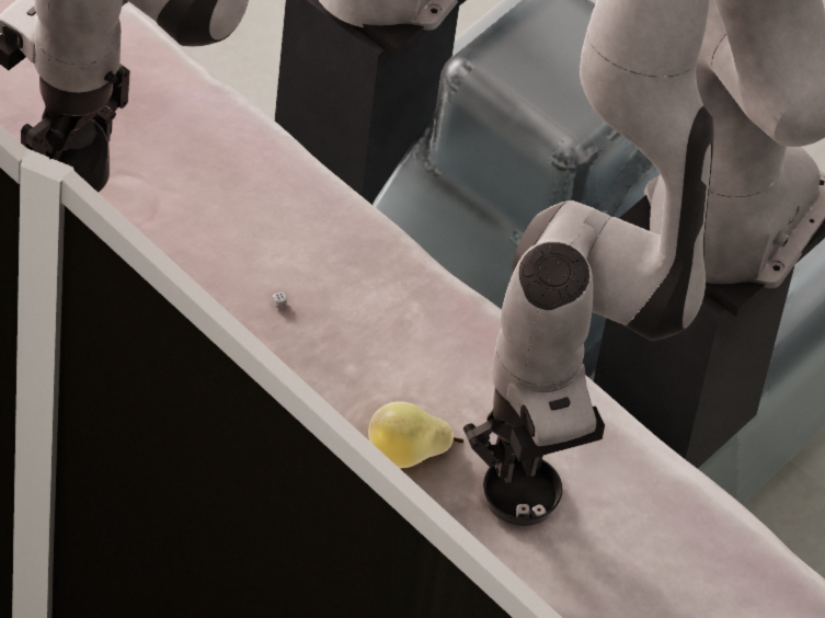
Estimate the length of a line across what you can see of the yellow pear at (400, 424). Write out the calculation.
Real size: about 7.6 cm
Endpoints: (381, 407), (434, 455)
Size in the image = sqrt((434 - 381)^2 + (455 - 407)^2) = 72 px
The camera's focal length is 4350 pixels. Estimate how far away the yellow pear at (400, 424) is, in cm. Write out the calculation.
Distance from the camera = focal length * real size / size in the image = 4350 * 7.6 / 72 = 459.2 cm
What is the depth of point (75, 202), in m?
3.42
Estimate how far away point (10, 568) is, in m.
3.90
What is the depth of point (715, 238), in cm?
465.0
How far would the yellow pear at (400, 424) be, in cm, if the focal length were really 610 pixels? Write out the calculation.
Distance from the camera = focal length * real size / size in the image = 610 * 7.6 / 72 = 64.4 cm
